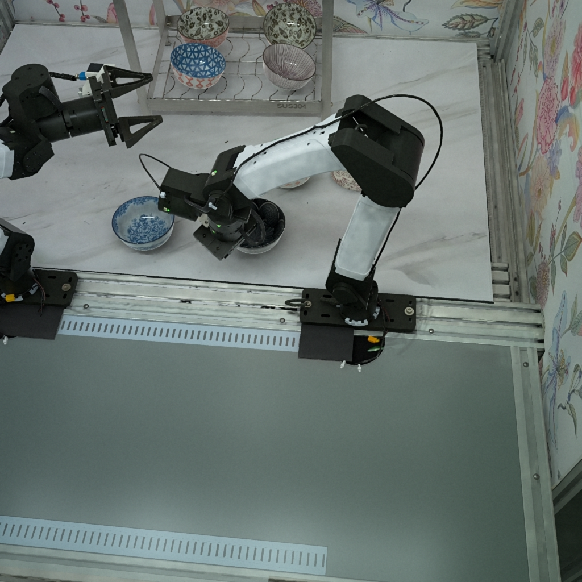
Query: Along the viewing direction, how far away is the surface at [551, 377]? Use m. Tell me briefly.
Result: About 1.12 m from the camera.
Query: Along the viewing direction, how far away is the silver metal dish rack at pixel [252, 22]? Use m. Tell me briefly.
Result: About 1.58 m from the camera.
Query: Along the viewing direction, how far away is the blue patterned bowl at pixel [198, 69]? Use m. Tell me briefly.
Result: About 1.50 m from the camera.
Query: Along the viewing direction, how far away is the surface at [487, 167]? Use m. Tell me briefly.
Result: About 1.42 m from the camera.
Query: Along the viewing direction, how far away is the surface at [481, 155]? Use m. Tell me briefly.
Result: About 1.41 m from the camera.
